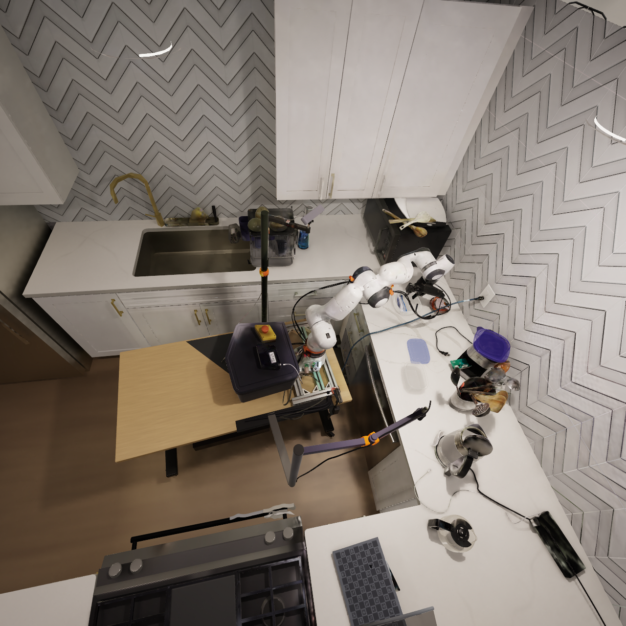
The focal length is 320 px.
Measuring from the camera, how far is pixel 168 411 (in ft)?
5.499

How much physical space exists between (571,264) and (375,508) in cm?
185.1

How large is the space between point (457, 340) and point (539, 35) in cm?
144.8

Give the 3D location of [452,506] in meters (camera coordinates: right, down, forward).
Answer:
(0.603, 0.838, 1.386)

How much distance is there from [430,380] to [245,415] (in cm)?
101.3

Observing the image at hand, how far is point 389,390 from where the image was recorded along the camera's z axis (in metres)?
1.678

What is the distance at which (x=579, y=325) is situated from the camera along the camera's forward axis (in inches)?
50.39

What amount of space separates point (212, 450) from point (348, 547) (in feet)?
4.430

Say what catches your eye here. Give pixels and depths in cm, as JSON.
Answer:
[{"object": "glass coffee container", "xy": [457, 539], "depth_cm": 123.7}, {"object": "kettle", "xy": [455, 455], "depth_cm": 136.1}, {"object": "dark rectangular block", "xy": [560, 553], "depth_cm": 129.3}, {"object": "chequered board", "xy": [363, 587], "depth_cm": 117.2}]

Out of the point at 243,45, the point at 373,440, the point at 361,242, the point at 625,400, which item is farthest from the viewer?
the point at 361,242

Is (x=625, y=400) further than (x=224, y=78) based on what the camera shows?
No

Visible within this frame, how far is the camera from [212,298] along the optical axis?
212.3 centimetres

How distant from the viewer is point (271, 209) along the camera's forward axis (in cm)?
208.3

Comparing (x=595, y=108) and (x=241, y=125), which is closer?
(x=595, y=108)

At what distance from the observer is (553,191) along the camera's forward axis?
1.350 meters

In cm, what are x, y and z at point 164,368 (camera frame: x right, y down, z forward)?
(-84.1, 31.6, 180.7)

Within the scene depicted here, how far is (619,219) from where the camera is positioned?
1.112 m

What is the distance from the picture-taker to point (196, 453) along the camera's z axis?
226.1 cm
